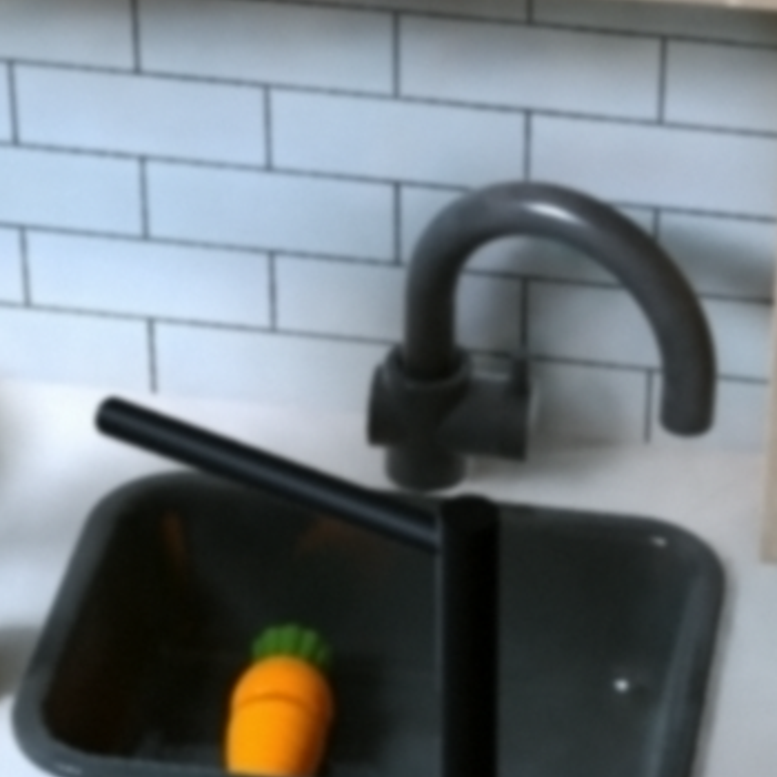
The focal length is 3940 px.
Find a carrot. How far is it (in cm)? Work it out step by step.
Pixel: (267, 733)
Edge pixels: (233, 694), (332, 706)
Size in pixels = √((332 − 233)² + (706 − 694)²) = 100 px
Physical size ≈ 3.8 cm
Depth = focal length × physical size / size in pixels = 3940 × 3.8 / 100 = 149.7 cm
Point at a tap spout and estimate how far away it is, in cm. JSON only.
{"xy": [671, 323], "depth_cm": 142.2}
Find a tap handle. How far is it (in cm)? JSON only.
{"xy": [525, 398], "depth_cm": 150.1}
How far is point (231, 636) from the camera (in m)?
1.541
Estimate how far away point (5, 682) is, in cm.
143.2
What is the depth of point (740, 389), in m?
1.524
